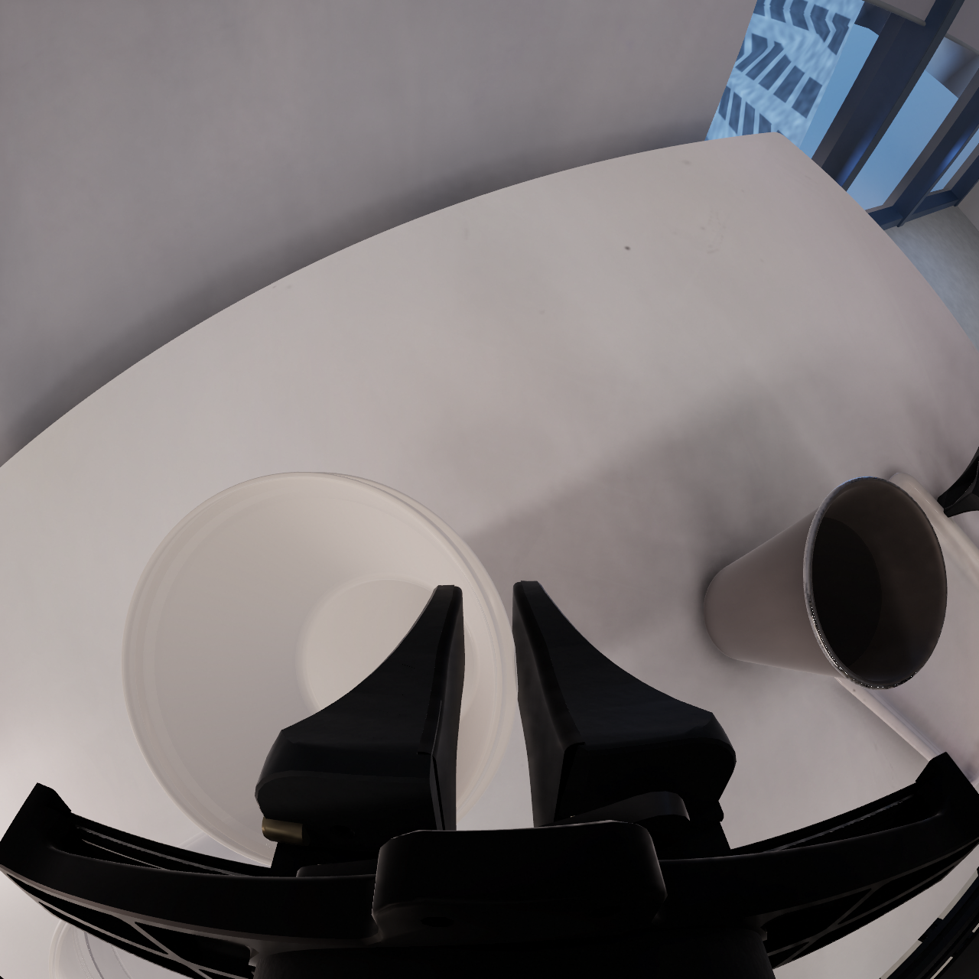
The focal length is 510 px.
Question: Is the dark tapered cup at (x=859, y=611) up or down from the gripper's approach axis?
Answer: down

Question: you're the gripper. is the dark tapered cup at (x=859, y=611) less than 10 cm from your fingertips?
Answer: no

